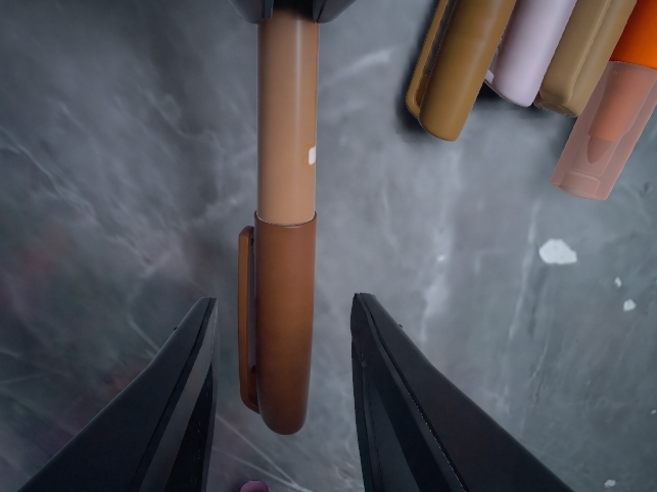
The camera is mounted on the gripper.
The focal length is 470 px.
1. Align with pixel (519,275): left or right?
Right
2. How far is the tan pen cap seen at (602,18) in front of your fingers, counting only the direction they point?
Approx. 3.2 centimeters
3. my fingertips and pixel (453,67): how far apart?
Approx. 7.6 centimeters
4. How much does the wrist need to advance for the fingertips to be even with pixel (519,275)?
Approx. 3.2 centimeters
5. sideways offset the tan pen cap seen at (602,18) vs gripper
7.4 centimeters to the right
